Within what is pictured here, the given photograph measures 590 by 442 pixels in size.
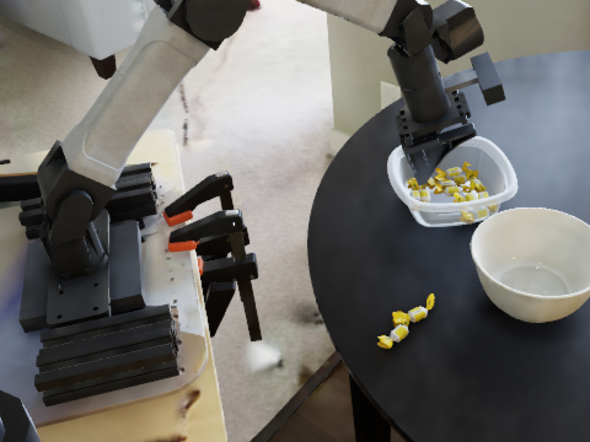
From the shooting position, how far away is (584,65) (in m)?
1.321

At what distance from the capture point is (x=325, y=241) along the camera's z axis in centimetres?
100.1

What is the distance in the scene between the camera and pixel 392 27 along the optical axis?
83.1cm

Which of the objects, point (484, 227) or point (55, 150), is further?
point (484, 227)

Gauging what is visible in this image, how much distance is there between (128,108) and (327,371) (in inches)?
44.62

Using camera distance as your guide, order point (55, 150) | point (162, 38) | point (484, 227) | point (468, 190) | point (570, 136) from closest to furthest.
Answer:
point (162, 38)
point (55, 150)
point (484, 227)
point (468, 190)
point (570, 136)

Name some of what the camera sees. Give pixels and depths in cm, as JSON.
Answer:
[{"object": "white bowl", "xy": [531, 278], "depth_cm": 89.2}, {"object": "yellow wrapped candy", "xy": [395, 334], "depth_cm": 84.0}]

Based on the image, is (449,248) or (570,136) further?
(570,136)

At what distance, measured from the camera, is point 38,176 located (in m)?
0.816

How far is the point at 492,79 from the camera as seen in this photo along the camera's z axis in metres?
0.896

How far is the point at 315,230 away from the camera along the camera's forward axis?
1.022m

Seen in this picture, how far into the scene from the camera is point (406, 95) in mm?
924

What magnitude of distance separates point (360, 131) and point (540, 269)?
433 millimetres

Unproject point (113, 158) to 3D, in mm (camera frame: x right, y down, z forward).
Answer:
(-200, -69, 786)

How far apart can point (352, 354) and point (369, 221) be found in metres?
0.248

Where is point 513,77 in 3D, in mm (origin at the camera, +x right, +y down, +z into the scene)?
(413, -271, 1309)

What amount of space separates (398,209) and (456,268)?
5.84 inches

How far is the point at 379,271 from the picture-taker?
94.2 cm
